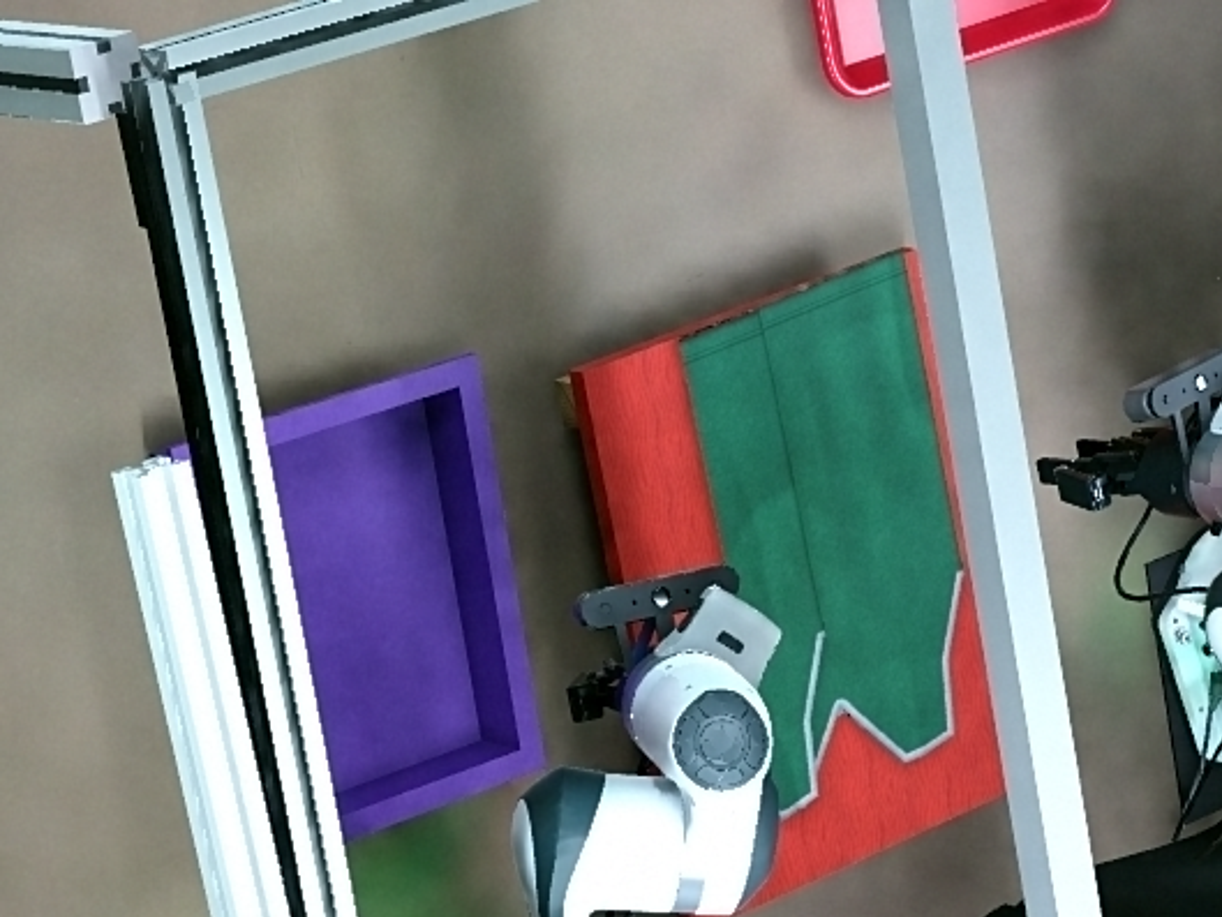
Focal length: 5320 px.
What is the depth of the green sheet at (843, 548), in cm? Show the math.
Actual size ≈ 40.9 cm
Endpoints: (790, 293), (885, 747)
Size in pixels = √((885 − 790)² + (747 − 293)²) = 464 px
Distance = focal length × actual size / size in pixels = 5320 × 40.9 / 464 = 468.9 cm
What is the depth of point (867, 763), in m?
4.554
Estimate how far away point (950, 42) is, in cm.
304.0
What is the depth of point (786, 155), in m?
4.513
